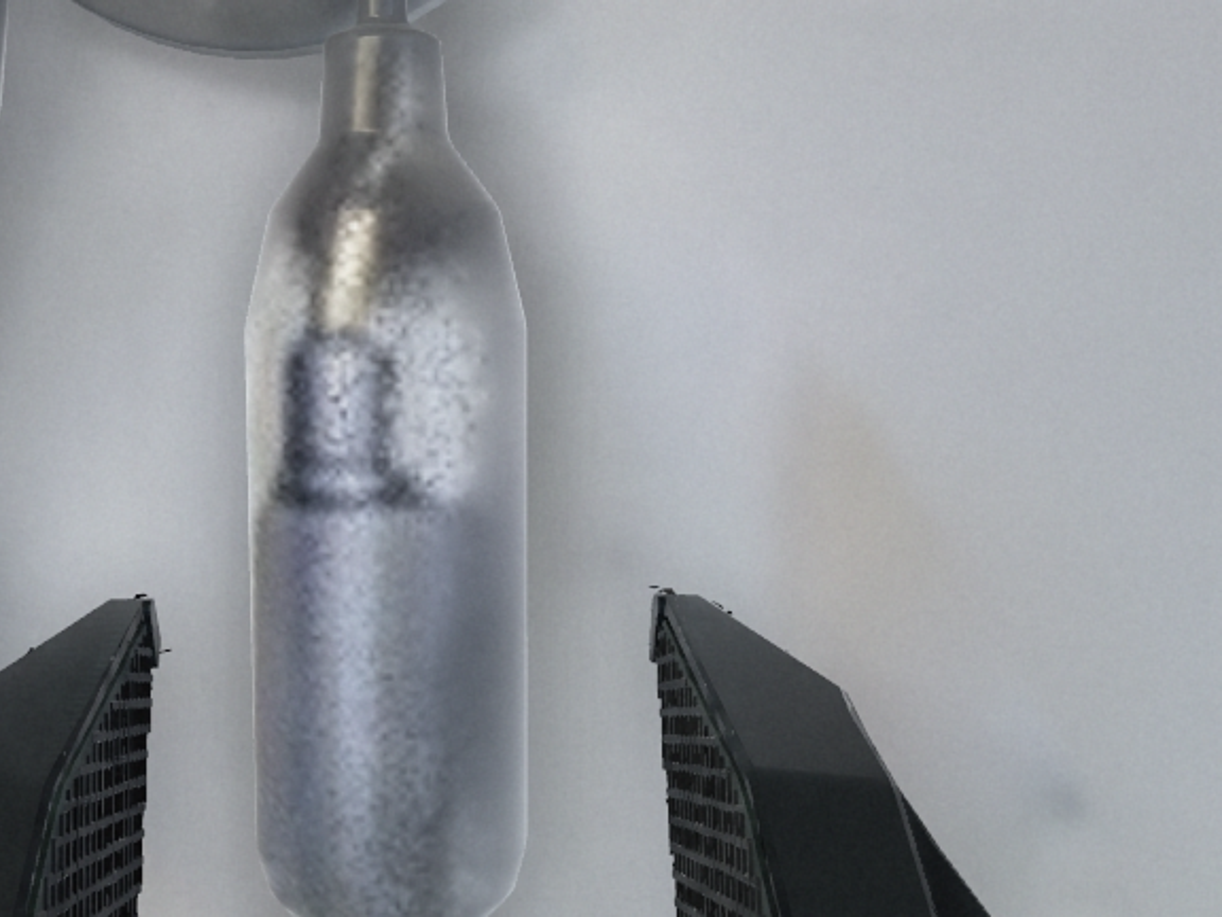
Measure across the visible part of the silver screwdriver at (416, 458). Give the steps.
Actual size ≈ 1.9 cm
Opposite edges: (248, 458), (525, 458)
Size in pixels = 525 - 248 = 277 px
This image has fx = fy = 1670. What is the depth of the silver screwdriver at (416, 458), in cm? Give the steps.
Distance from the camera = focal length * actual size / size in pixels = 1670 * 1.9 / 277 = 11.5 cm
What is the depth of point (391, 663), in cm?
11.0
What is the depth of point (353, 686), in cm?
11.0
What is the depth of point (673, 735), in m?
0.10
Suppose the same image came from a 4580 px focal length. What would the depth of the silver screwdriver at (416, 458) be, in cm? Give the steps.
Distance from the camera = focal length * actual size / size in pixels = 4580 * 1.9 / 277 = 31.4 cm
